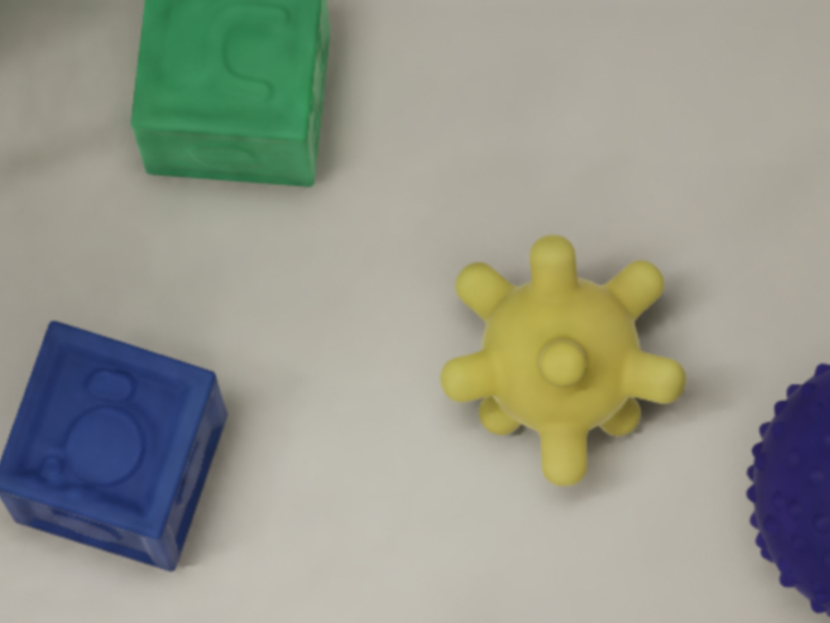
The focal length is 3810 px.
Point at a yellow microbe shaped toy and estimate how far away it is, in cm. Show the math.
Pixel: (575, 380)
Endpoints: (478, 411), (652, 264)
Span in pixels = √((652 − 478)² + (411 − 264)²) = 228 px
Actual span ≈ 7.1 cm
Distance from the camera = focal length × actual span / span in pixels = 3810 × 7.1 / 228 = 118.6 cm
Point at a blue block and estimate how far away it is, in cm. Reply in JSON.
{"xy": [128, 439], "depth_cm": 114.0}
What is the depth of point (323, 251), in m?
1.205
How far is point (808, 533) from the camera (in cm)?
110.6
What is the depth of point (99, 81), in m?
1.223
